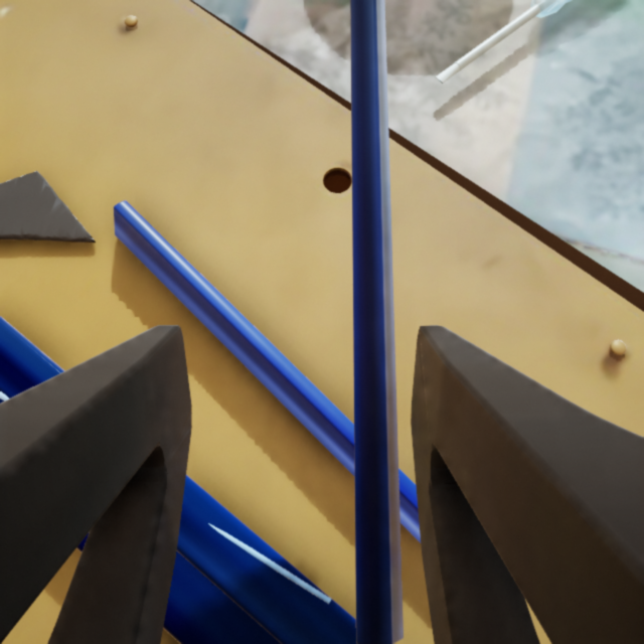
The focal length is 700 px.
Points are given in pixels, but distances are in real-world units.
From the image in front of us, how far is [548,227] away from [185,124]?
0.12m

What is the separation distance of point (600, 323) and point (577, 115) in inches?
3.32

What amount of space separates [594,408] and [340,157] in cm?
9.7

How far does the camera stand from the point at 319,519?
0.557 feet

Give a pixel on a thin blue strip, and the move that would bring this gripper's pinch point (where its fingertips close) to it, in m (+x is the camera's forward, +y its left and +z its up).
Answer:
(244, 333), offset (0.088, 0.017, 0.003)

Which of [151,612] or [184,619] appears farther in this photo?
[184,619]

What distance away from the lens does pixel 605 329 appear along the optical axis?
0.602ft

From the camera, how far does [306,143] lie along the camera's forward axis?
0.671 feet

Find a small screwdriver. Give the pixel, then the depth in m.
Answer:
[539,6], 0.237 m

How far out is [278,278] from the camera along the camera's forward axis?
191 mm

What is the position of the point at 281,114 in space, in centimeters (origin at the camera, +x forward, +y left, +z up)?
(20.8, 1.2, 6.1)

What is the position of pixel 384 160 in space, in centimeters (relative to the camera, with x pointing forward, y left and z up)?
(11.1, -1.0, 2.5)

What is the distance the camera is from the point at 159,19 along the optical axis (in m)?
0.22

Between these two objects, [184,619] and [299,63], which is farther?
[299,63]

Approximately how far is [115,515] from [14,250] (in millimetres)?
146

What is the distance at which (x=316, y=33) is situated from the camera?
0.804ft

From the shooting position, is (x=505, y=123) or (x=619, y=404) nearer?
(x=619, y=404)

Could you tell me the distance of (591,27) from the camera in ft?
0.80

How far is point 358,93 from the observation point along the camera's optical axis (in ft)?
0.36
